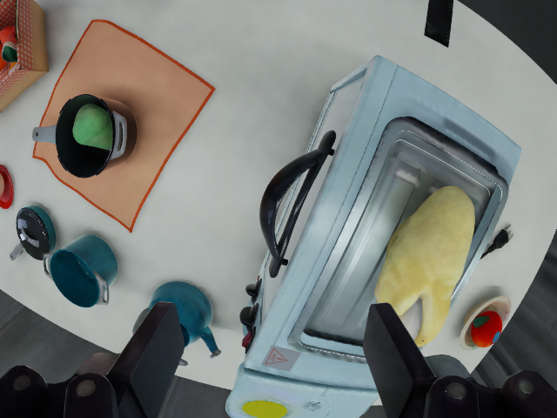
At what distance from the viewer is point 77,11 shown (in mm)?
306

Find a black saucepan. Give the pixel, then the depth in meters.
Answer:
[65, 143], 0.318 meters

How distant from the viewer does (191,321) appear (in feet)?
1.33

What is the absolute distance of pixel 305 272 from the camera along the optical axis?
220 millimetres

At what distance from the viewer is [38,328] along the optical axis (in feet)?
1.78

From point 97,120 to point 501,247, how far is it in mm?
764

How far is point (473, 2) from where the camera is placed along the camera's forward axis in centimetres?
92.0

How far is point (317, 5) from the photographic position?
32.8 cm

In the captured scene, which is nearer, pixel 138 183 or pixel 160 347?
pixel 160 347

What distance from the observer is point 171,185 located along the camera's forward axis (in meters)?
0.40

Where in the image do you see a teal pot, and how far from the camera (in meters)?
[95, 266], 0.371 meters

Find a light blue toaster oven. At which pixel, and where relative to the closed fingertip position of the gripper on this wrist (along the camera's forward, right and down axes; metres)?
(274,387), offset (0.166, -0.002, 0.158)

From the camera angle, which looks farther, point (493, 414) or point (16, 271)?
point (16, 271)

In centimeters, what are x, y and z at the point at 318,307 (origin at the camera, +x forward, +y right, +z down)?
(24.2, 3.7, 9.2)

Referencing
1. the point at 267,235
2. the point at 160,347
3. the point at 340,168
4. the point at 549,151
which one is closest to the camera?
the point at 160,347

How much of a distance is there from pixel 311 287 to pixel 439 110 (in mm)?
180

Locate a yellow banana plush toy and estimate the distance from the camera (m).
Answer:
(434,272), 0.164 m

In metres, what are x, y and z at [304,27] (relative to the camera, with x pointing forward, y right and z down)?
(0.339, 0.037, -0.264)

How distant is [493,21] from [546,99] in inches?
46.88

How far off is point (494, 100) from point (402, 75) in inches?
14.52

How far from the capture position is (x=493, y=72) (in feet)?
1.14
